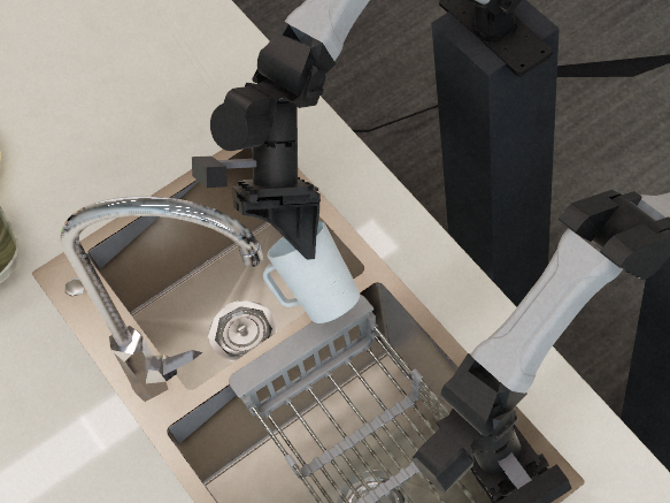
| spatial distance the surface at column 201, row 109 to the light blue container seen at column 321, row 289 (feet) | 1.6 |
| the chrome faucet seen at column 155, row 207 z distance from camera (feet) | 4.4 |
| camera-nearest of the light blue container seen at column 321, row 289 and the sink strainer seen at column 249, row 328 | light blue container |
